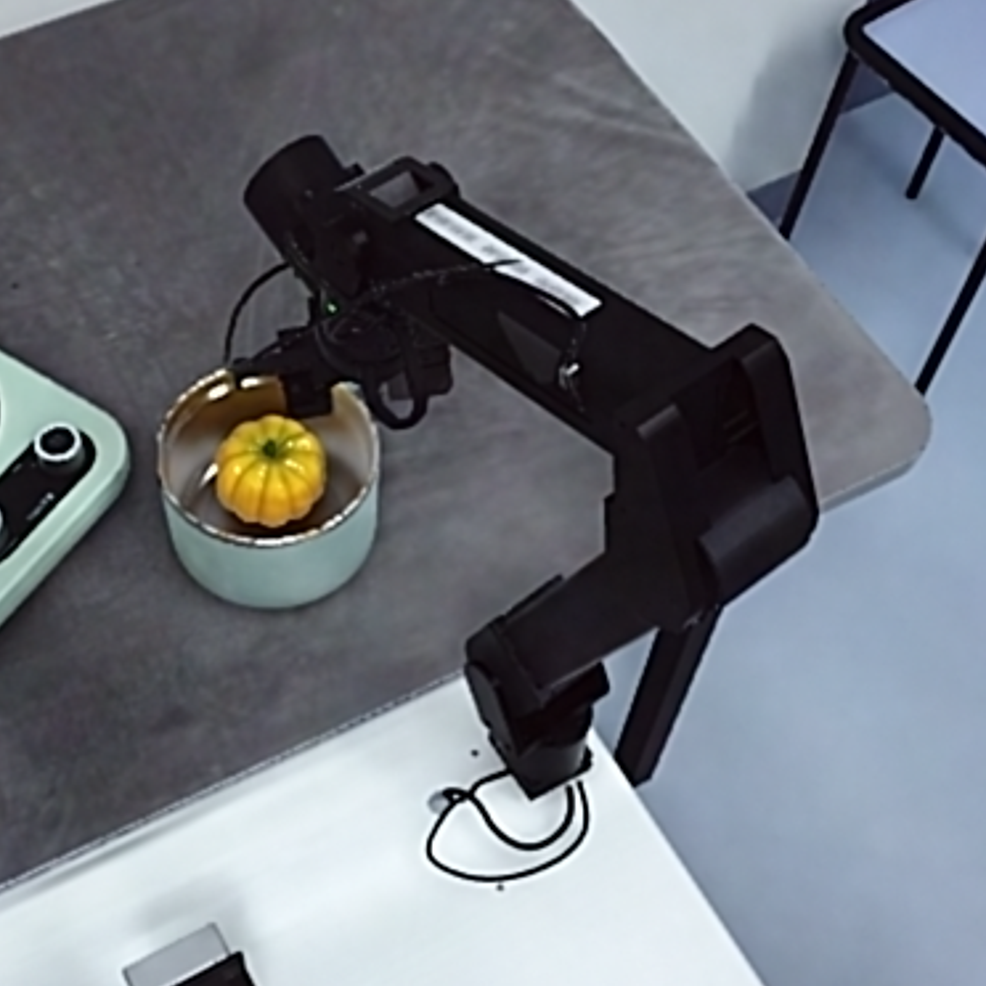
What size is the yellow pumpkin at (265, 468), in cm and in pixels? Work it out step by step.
True span ≈ 7.8 cm
Edges: (227, 440), (312, 503)
Span in the image = sqrt((312 - 227)^2 + (503 - 440)^2) = 106 px
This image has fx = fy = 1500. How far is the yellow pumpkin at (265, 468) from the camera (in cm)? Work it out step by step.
Distance = focal length * true span / span in the image = 1500 * 7.8 / 106 = 110.4 cm
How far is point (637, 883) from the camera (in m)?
1.002
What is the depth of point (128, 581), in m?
1.117
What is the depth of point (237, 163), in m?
1.322
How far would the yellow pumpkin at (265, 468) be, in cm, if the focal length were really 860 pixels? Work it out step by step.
Distance = focal length * true span / span in the image = 860 * 7.8 / 106 = 63.3 cm
